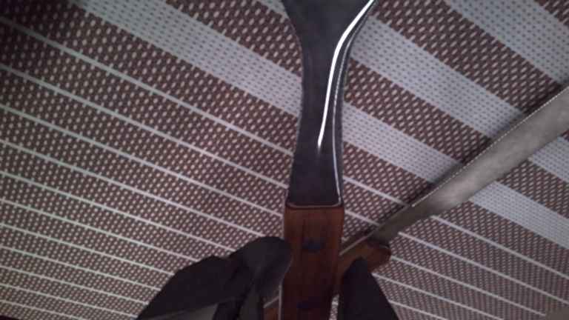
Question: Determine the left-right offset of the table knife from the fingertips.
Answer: Right: 0.9in.

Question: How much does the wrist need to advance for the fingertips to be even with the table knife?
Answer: 1.3in.

